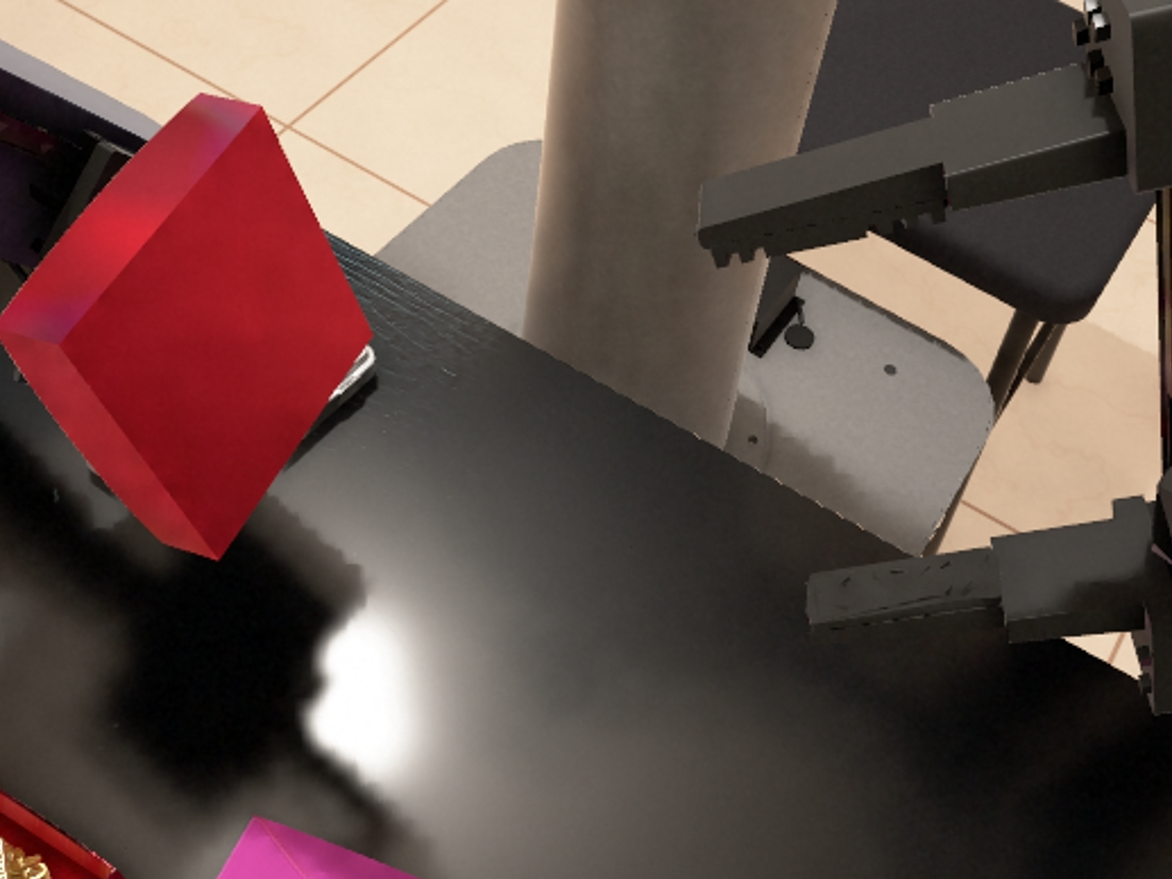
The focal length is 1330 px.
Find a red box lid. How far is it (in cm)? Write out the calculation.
Location: (173, 304)
Opposite edges: (86, 458), (310, 206)
Size in the image = sqrt((310 - 86)^2 + (458 - 206)^2) = 337 px
Real size: about 8.2 cm
Distance = focal length * real size / size in the image = 1330 * 8.2 / 337 = 32.4 cm
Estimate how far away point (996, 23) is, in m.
1.287
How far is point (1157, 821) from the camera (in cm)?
53.8
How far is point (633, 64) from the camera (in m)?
0.739
